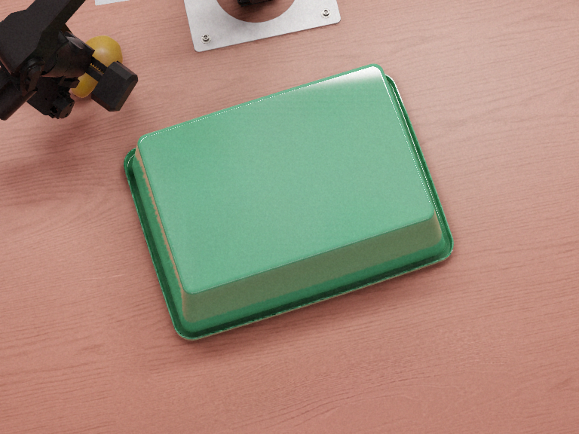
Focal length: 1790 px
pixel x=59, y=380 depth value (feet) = 8.1
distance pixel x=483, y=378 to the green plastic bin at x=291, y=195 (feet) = 1.2
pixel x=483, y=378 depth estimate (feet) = 8.1
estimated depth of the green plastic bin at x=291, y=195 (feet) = 7.9
